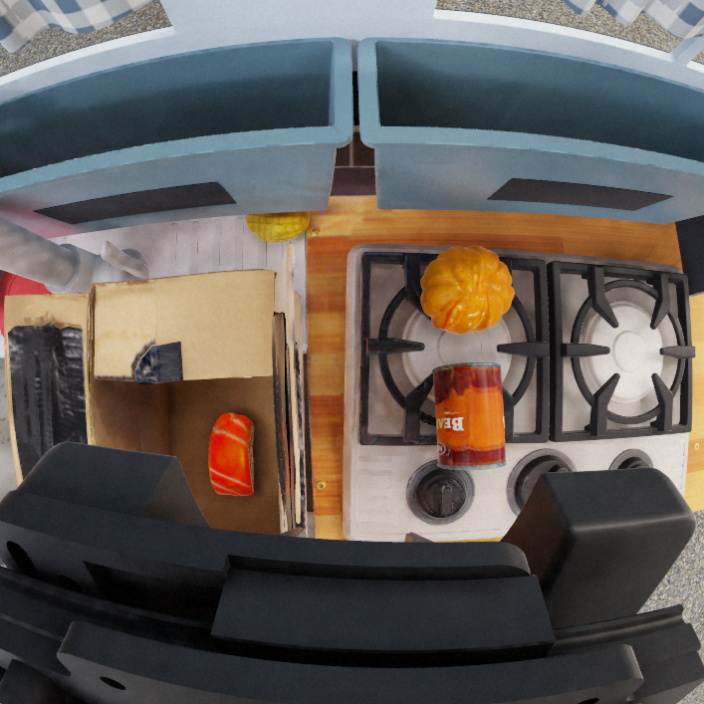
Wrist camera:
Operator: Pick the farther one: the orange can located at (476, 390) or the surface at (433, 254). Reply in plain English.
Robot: Farther: the surface at (433, 254)
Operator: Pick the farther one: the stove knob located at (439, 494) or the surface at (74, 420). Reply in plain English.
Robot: Farther: the stove knob located at (439, 494)
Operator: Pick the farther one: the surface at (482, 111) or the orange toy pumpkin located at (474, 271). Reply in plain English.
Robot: Farther: the orange toy pumpkin located at (474, 271)
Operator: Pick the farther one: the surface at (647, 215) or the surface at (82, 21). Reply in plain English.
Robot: Farther: the surface at (647, 215)
